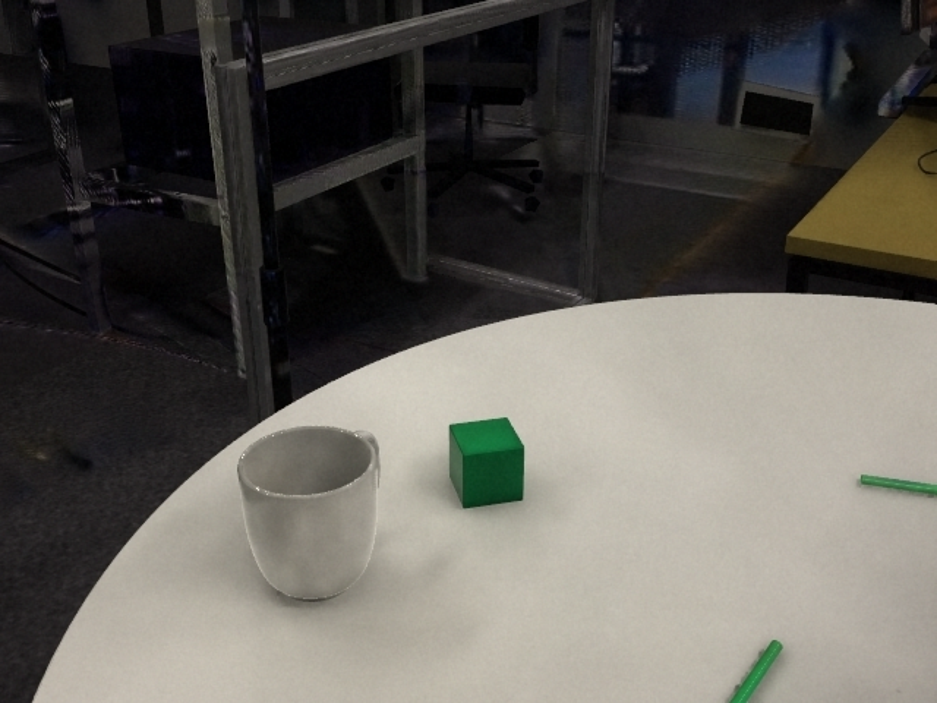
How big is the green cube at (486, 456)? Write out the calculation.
Actual size: about 6.8 cm
Opposite edges: (486, 420), (486, 505)
Size in pixels = 505 - 420 = 85 px
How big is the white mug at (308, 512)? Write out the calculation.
Actual size: about 12.1 cm
Opposite edges: (308, 426), (308, 601)
Size in pixels = 601 - 426 = 175 px
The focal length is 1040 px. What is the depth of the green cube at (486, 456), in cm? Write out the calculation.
Distance from the camera = focal length * actual size / size in pixels = 1040 * 6.8 / 85 = 83.2 cm
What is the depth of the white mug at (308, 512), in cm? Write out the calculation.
Distance from the camera = focal length * actual size / size in pixels = 1040 * 12.1 / 175 = 71.9 cm
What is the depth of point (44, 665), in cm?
170.1
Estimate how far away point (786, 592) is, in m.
0.723
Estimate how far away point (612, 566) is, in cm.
75.0
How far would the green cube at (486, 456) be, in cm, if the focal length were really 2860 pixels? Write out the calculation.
Distance from the camera = focal length * actual size / size in pixels = 2860 * 6.8 / 85 = 228.8 cm
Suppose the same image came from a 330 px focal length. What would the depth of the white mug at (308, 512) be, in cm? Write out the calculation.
Distance from the camera = focal length * actual size / size in pixels = 330 * 12.1 / 175 = 22.8 cm
